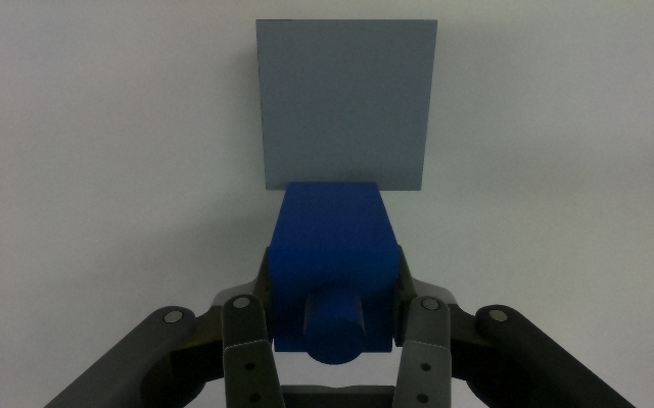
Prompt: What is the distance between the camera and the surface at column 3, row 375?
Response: 15.3 in

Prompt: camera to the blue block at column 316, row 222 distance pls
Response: 5.9 in

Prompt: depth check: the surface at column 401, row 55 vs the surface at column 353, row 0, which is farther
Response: the surface at column 353, row 0

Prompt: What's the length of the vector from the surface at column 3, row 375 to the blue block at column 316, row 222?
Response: 17.0 in

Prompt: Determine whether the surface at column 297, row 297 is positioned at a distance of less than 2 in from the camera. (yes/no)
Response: no

